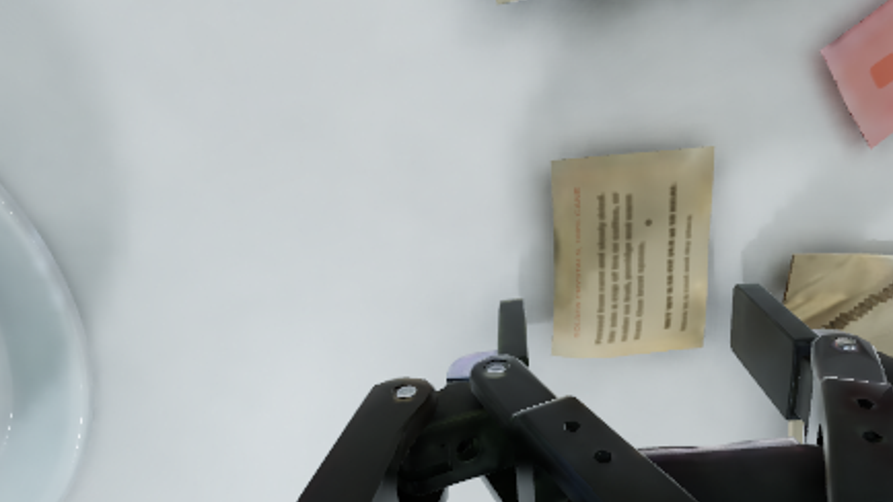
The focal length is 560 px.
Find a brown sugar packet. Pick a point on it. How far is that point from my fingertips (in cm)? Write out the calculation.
Where the fingertips would meet: pixel (626, 315), depth ~ 17.1 cm
Brown sugar packet: pixel (608, 214), depth ~ 15.8 cm
Ahead = object depth - fingertip depth = 15.8 - 17.1 = -1.3 cm
Right of the fingertips ~ -0.7 cm
Down from the fingertips ~ -2.9 cm
Total distance = sqrt(ahead**2 + right**2 + down**2) = sqrt((-1.3)**2 + (-0.7)**2 + (-2.9)**2) = 3.3 cm
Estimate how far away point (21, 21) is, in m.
0.146
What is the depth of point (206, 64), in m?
0.151
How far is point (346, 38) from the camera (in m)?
0.150
